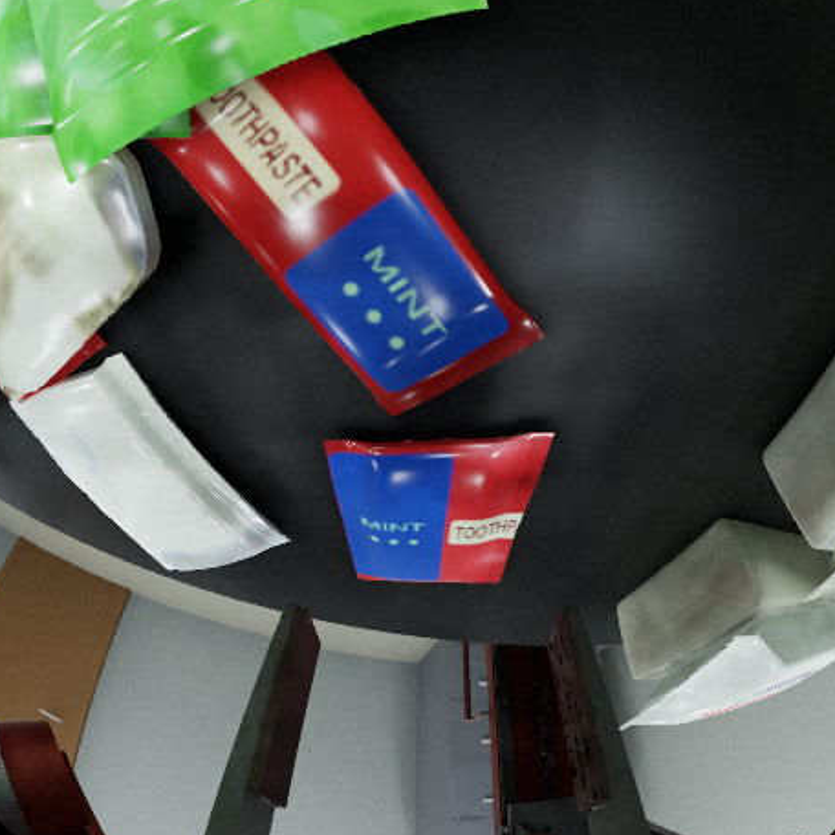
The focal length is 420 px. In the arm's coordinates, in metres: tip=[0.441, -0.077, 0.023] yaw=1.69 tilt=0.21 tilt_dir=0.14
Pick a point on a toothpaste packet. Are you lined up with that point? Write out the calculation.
Toothpaste packet: at (436, 502)
Going straight down, the gripper lands at: (433, 519)
Offset right in the picture: about 0.001 m
Offset up in the picture: about 0.010 m
Picture right, in the arm's axes = (cos(yaw), sin(yaw)) = (cos(1.69), sin(1.69)) = (-0.119, 0.993)
Picture up, in the arm's axes = (-sin(yaw), cos(yaw)) = (-0.993, -0.119)
Move = offset right * picture right + offset up * picture up = 0.001 * (-0.119, 0.993) + 0.010 * (-0.993, -0.119) = (-0.010, 0.000) m
Target = tip + move = (0.441, -0.077) + (-0.010, 0.000) = (0.431, -0.077) m
Distance to move = sqrt((-0.010)^2 + 0.000^2) = 0.010 m
Lined up (within 0.02 m)? 0.010 < 0.02, so yes
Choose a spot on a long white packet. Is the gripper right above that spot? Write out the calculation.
Long white packet: at (163, 487)
Going straight down, the gripper lands at: (433, 519)
Offset right in the picture: about -0.099 m
Offset up in the picture: about 0.013 m
Picture right, in the arm's axes = (cos(yaw), sin(yaw)) = (cos(1.69), sin(1.69)) = (-0.119, 0.993)
Picture up, in the arm's axes = (-sin(yaw), cos(yaw)) = (-0.993, -0.119)
Move = offset right * picture right + offset up * picture up = -0.099 * (-0.119, 0.993) + 0.013 * (-0.993, -0.119) = (-0.001, -0.100) m
Target = tip + move = (0.441, -0.077) + (-0.001, -0.100) = (0.440, -0.177) m
Distance to move = sqrt((-0.001)^2 + (-0.100)^2) = 0.100 m
Lined up (within 0.02 m)? 0.100 >= 0.02, so no
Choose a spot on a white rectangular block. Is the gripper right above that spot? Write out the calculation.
White rectangular block: at (707, 577)
Going straight down, the gripper lands at: (433, 519)
Offset right in the picture: about 0.121 m
Offset up in the picture: about -0.040 m
Picture right, in the arm's axes = (cos(yaw), sin(yaw)) = (cos(1.69), sin(1.69)) = (-0.119, 0.993)
Picture up, in the arm's axes = (-sin(yaw), cos(yaw)) = (-0.993, -0.119)
Move = offset right * picture right + offset up * picture up = 0.121 * (-0.119, 0.993) + (-0.040) * (-0.993, -0.119) = (0.025, 0.125) m
Target = tip + move = (0.441, -0.077) + (0.025, 0.125) = (0.466, 0.048) m
Distance to move = sqrt(0.025^2 + 0.125^2) = 0.127 m
Lined up (within 0.02 m)? 0.127 >= 0.02, so no
